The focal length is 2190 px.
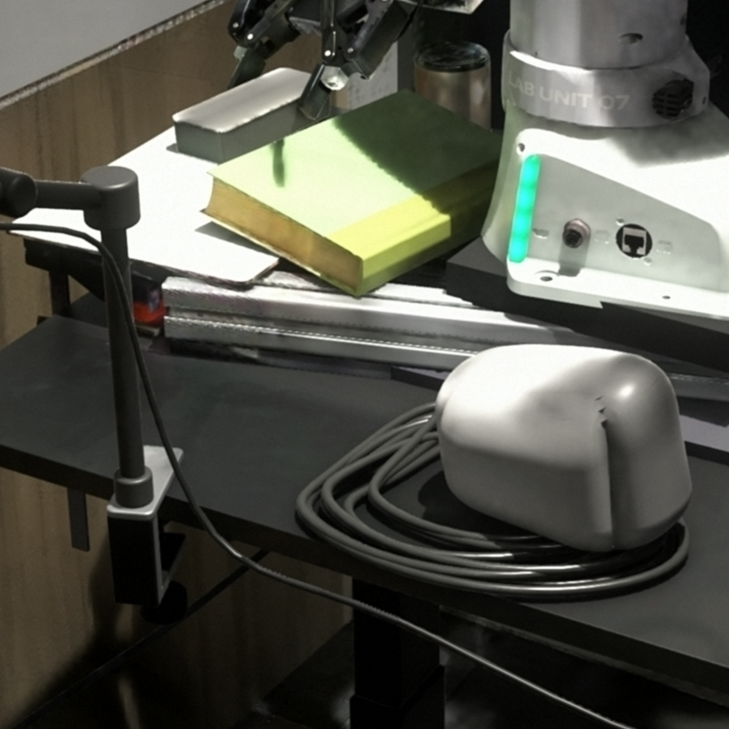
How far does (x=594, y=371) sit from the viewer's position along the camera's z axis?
1200 mm

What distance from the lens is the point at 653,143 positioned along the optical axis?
134.3cm

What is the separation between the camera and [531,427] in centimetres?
120.1

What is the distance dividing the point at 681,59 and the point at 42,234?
1.488 ft

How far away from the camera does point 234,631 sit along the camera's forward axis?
2.56 m

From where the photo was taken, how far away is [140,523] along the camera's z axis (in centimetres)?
128.8

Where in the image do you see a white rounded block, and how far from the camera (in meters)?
(516, 457), 1.208 meters

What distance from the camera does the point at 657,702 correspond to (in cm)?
264.8

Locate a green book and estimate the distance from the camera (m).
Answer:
[370,158], 1.518 m

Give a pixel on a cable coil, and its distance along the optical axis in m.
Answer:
(428, 570), 1.218 m

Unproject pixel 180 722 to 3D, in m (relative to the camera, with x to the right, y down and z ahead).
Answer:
(-0.210, 0.409, 2.507)

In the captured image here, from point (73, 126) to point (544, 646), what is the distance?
103.2 cm

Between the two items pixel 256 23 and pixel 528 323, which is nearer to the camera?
pixel 528 323

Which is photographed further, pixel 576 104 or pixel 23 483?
pixel 23 483

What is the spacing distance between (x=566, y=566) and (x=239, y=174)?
0.41 metres

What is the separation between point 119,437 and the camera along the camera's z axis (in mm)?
1272

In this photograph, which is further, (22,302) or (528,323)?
(22,302)

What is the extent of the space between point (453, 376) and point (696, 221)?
0.19 meters

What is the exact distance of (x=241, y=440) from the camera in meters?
1.37

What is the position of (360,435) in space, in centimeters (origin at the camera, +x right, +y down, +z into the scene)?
(-0.3, 4.4, 137.0)
